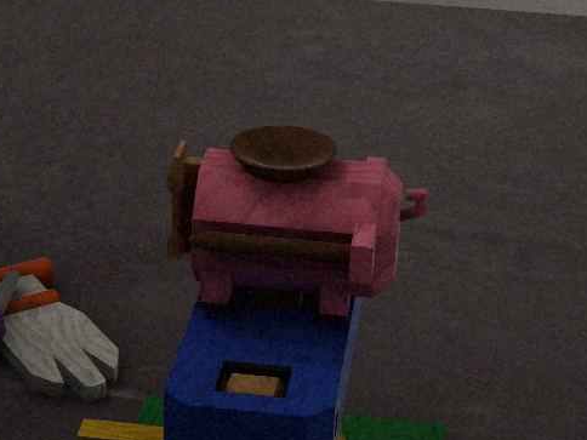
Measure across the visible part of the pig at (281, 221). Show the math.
Real span ≈ 8.1 cm
Edges: (171, 210), (398, 233)
Span in pixels = √((398 - 171)² + (233 - 210)²) = 228 px
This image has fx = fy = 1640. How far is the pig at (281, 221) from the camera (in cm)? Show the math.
Depth = focal length × real span / span in pixels = 1640 × 8.1 / 228 = 58.3 cm
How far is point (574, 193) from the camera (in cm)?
95.8
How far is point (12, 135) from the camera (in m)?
1.007
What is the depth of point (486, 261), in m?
0.875
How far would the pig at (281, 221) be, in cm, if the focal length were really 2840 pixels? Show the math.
Depth = focal length × real span / span in pixels = 2840 × 8.1 / 228 = 100.9 cm
